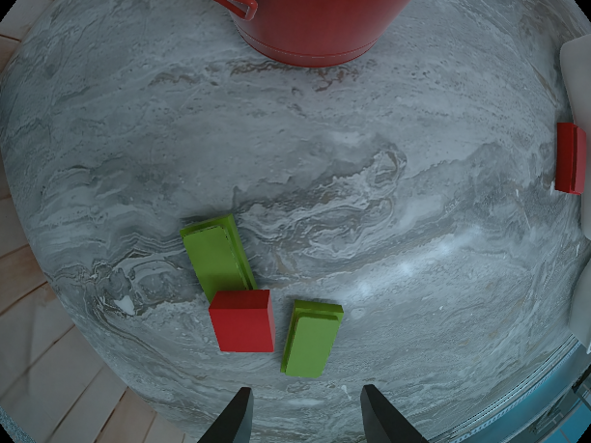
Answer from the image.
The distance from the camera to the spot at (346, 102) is 12 cm.
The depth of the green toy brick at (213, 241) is 13 cm.
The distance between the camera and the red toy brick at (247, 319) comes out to 12 cm.
